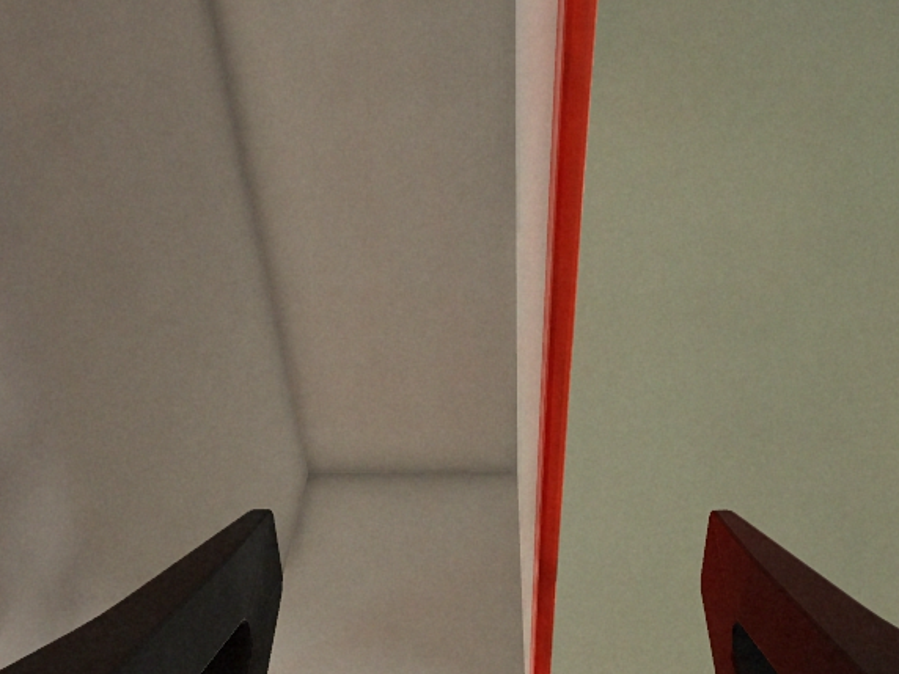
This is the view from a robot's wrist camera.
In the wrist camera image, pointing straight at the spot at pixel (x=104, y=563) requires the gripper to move down.
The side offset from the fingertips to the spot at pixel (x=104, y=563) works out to 9.9cm to the left.
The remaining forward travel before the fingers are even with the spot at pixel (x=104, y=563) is 7.0cm.
